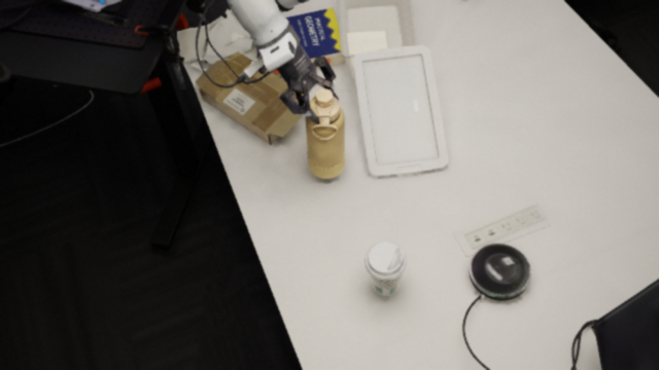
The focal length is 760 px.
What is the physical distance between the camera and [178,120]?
252.3cm

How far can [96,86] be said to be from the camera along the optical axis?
1.96m

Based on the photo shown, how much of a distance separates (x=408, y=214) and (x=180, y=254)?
3.567 ft

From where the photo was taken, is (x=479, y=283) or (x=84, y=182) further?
(x=84, y=182)

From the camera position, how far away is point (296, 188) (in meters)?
1.91

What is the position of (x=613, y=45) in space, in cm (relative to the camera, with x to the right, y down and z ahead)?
(111.0, -54.6, 299.3)

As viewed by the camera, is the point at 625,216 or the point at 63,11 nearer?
the point at 625,216

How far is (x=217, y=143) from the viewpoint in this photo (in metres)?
2.00

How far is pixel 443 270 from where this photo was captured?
68.95 inches

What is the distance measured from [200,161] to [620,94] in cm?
145.7

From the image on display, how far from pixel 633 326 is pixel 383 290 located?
1.696 ft

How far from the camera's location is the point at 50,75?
6.540 feet

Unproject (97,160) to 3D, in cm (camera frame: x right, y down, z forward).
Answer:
(-88.3, -9.2, 290.7)

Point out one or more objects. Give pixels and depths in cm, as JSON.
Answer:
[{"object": "white box lid", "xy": [408, 72], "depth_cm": 197.1}, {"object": "yellow bottle", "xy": [331, 165], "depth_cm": 185.0}, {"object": "black round speakerphone", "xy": [490, 278], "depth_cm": 169.3}]

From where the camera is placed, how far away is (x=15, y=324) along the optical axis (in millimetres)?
2538

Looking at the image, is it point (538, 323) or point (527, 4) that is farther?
point (527, 4)

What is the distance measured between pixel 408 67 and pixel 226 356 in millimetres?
1101

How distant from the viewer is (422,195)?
6.136 feet
